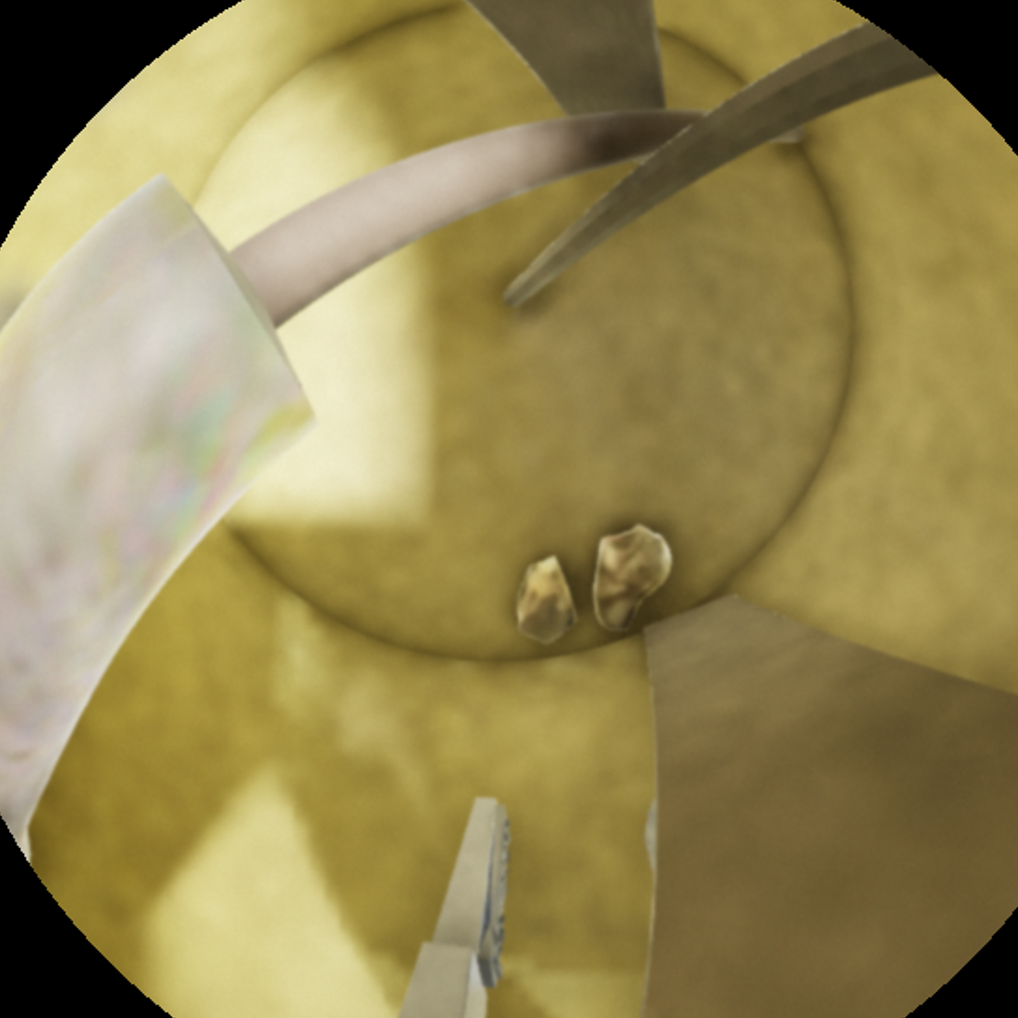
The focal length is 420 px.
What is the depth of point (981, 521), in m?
0.072
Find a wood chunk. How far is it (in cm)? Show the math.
Pixel: (547, 597)
Edge pixels: (518, 610), (570, 593)
Size in pixels = √((570 - 518)² + (610 - 593)²) = 55 px
Real size ≈ 2.0 cm
Depth = focal length × real size / size in pixels = 420 × 2.0 / 55 = 15.3 cm
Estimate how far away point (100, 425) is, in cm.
1.6
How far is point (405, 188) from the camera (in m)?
0.030
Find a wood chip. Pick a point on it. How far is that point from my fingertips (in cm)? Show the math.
Where the fingertips would meet: pixel (578, 824), depth ≈ 7.8 cm
Wood chip: pixel (639, 575), depth ≈ 14.2 cm
Forward = object depth - fingertip depth = 14.2 - 7.8 = 6.4 cm
Right of the fingertips ≈ 2.6 cm
Down from the fingertips ≈ -5.0 cm
Distance = √(forward² + right² + down²) = √(6.4² + 2.6² + (-5.0)²) = 8.5 cm
